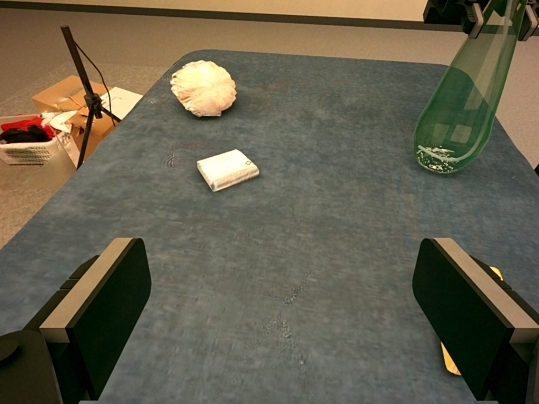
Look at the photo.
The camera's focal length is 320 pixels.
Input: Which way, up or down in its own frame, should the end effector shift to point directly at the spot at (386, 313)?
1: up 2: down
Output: 2
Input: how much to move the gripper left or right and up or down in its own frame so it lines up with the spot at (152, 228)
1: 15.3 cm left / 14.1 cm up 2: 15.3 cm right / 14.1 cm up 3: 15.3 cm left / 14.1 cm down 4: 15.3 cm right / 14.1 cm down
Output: 3
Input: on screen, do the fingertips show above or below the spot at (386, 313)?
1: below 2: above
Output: 2
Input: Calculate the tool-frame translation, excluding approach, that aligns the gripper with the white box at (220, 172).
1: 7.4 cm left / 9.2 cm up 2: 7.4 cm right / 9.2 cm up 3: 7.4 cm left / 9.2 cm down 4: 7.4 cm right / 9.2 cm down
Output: 3
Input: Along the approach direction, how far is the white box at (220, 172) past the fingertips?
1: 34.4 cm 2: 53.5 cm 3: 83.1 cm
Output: 1
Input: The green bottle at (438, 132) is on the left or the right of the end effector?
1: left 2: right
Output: 2
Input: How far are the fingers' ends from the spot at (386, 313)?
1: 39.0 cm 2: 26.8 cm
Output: 2
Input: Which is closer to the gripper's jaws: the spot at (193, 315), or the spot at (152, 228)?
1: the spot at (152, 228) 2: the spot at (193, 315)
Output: 2
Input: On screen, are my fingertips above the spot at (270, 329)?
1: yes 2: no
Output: 1
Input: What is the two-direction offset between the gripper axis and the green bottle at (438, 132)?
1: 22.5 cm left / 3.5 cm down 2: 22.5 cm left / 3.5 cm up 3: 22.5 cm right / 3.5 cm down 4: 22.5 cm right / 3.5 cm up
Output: 3
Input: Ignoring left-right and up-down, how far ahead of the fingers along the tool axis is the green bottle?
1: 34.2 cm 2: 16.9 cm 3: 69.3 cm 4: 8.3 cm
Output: 1
